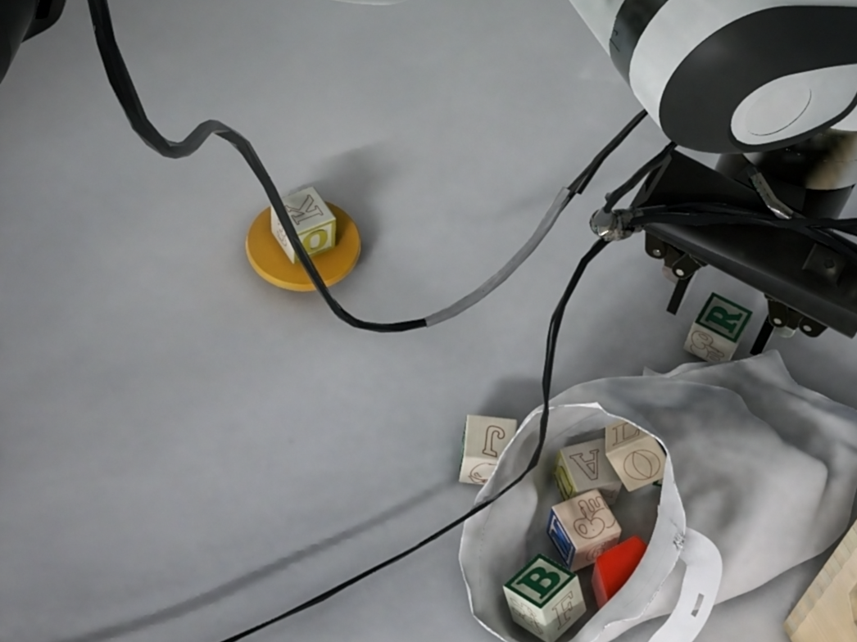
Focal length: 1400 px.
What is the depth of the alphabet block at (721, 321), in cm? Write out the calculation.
Physical size ≈ 4.1 cm
Opposite edges: (703, 358), (732, 301)
Size in pixels = √((732 − 703)² + (358 − 301)²) = 64 px
Depth = focal length × physical size / size in pixels = 1400 × 4.1 / 64 = 89.7 cm
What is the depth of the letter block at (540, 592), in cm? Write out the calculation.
Physical size ≈ 4.1 cm
Opposite edges: (519, 571), (570, 624)
Size in pixels = √((570 − 519)² + (624 − 571)²) = 74 px
Depth = focal length × physical size / size in pixels = 1400 × 4.1 / 74 = 77.6 cm
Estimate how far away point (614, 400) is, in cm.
71.8
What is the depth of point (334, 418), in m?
0.848
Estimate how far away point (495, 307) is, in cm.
91.1
